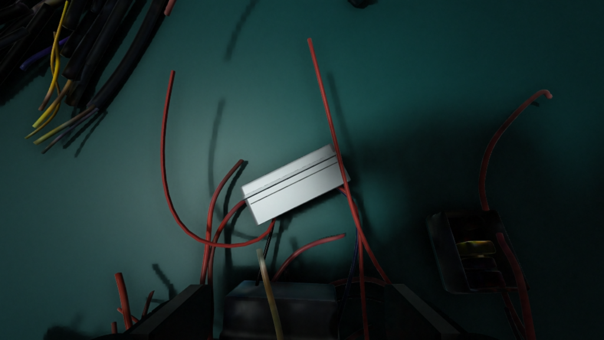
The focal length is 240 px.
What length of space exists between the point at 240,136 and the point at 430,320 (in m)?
0.110

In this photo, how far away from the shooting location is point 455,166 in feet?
0.426

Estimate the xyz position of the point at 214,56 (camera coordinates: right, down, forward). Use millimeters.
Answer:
(-49, -63, 134)

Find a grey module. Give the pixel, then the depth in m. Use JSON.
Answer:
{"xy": [295, 179], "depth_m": 0.100}

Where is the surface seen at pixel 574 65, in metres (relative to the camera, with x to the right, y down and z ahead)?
(0.156, -0.060, 0.138)

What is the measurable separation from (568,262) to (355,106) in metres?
0.137

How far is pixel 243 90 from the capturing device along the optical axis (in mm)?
132

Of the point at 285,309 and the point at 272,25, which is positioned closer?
the point at 285,309

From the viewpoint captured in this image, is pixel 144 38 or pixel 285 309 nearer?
pixel 285 309

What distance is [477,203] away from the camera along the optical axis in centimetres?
12.8

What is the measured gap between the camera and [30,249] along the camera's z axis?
0.121 m

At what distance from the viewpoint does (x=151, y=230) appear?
0.123 metres

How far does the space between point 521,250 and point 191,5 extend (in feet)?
0.734

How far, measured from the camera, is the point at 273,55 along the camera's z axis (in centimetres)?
13.5

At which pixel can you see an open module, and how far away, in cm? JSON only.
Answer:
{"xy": [468, 260], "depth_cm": 10.4}

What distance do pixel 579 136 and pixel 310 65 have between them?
0.154 meters

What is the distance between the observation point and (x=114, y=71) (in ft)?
0.420

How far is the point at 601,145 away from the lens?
0.133m

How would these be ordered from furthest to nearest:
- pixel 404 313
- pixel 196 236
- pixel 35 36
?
pixel 35 36, pixel 196 236, pixel 404 313
